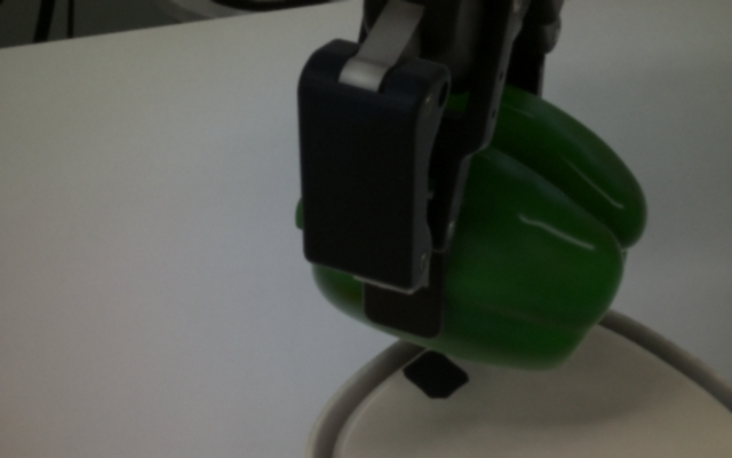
What's the camera depth reading for the spot at pixel [187, 210], in millimetres? Reply in plain English. Answer: Roughly 715 millimetres.
What's the camera depth reading for the spot at pixel [360, 61], in millimetres? Reply in plain English. Answer: Roughly 312 millimetres.
What's the camera depth reading for the spot at pixel [62, 242], in millimetres? Reply in plain English. Answer: Roughly 699 millimetres.
